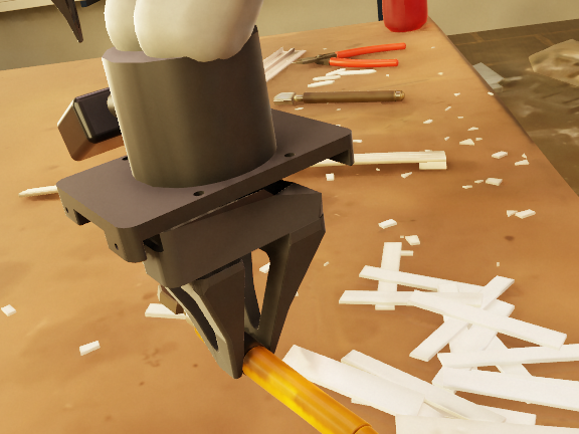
In camera coordinates, the white plastic molding strip seen at x=282, y=59 has a depth of 110 cm.
In camera coordinates, the brown glass cutter seen at x=355, y=96 has a depth of 83 cm.
The orange handled glass cutter seen at x=262, y=368 has a depth from the camera of 28 cm.
The camera is separated from the spot at x=290, y=320 by 42 cm.
